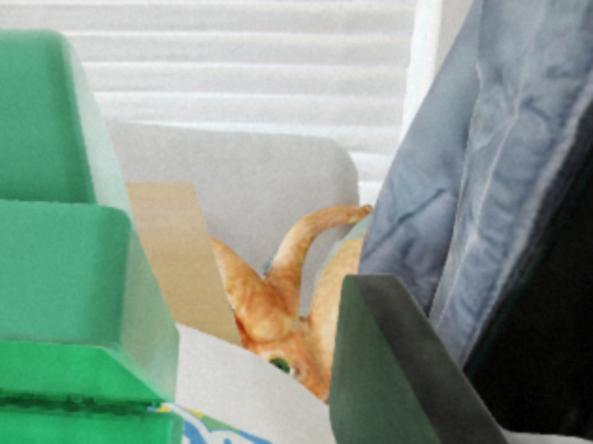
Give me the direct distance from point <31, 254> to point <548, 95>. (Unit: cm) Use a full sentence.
The segment joining point <31, 254> and point <548, 95> has a length of 29.5 centimetres.
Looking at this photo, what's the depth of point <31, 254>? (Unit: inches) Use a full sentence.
Looking through the camera, point <31, 254> is about 2.6 inches away.
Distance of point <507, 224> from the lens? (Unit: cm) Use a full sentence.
The camera is separated from point <507, 224> by 35.2 centimetres.
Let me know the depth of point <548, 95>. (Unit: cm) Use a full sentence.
The z-distance from the camera to point <548, 95> is 33.0 centimetres.
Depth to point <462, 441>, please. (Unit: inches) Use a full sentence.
The depth of point <462, 441> is 2.6 inches.
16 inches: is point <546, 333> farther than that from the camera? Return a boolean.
True
